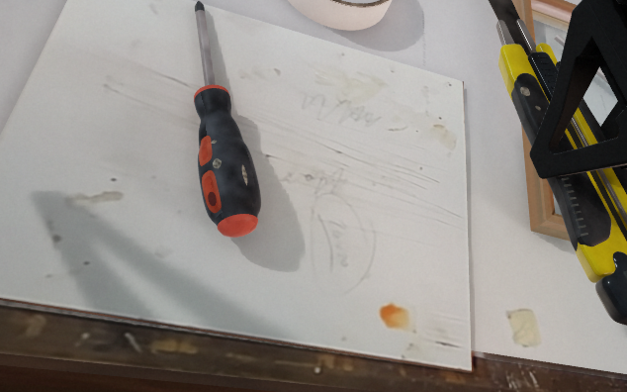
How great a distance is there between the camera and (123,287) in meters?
0.26

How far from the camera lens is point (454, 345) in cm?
29.1

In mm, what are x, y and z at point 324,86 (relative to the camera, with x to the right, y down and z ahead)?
(7, -68, 349)

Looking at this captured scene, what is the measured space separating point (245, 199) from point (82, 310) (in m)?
0.09

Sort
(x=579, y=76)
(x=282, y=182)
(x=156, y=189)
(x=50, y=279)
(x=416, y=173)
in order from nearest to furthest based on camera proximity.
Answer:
(x=579, y=76) → (x=50, y=279) → (x=156, y=189) → (x=282, y=182) → (x=416, y=173)

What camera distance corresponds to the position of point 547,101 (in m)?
0.27

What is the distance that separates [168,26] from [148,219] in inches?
4.98

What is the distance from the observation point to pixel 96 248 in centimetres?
26.2

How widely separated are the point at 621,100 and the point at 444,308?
0.471 feet

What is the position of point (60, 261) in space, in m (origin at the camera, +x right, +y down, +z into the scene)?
(-0.114, 0.030, 0.255)

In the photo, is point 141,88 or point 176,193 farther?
point 141,88

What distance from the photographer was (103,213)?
0.27 meters

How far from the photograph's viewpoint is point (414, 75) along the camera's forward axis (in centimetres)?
37.7

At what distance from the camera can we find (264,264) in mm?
282

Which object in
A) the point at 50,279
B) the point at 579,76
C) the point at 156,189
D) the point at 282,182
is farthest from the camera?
the point at 282,182

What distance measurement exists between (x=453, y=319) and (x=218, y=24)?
0.735 feet

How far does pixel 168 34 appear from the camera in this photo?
1.093 feet

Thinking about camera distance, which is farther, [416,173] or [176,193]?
[416,173]

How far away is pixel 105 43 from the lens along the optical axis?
1.041ft

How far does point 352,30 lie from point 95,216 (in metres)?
0.21

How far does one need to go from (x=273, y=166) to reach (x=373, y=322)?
10.1 centimetres

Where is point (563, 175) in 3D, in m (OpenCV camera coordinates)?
(0.112, -0.009, 0.245)
